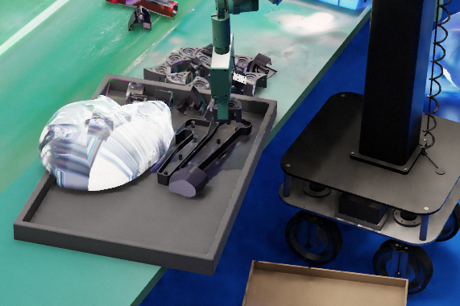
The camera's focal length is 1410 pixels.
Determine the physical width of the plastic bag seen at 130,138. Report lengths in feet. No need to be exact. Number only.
1
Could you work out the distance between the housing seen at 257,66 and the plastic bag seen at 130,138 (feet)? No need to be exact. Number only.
2
